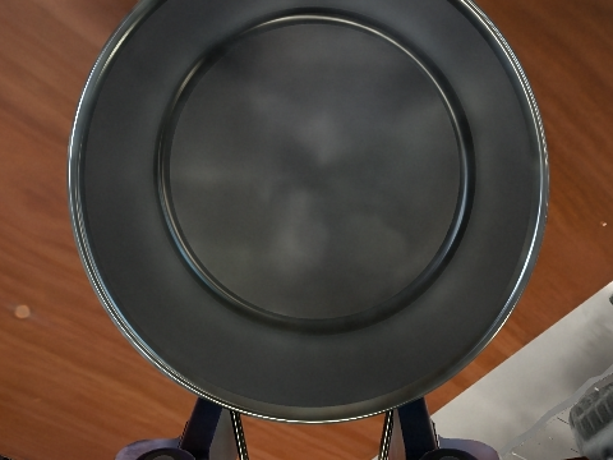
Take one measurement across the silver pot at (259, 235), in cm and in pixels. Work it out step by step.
Real size ≈ 9.4 cm
Edge pixels: (73, 229), (545, 229)
Size in pixels = 545 − 73 = 472 px
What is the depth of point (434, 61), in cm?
21.6
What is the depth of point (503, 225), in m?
0.18
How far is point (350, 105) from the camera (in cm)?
22.1
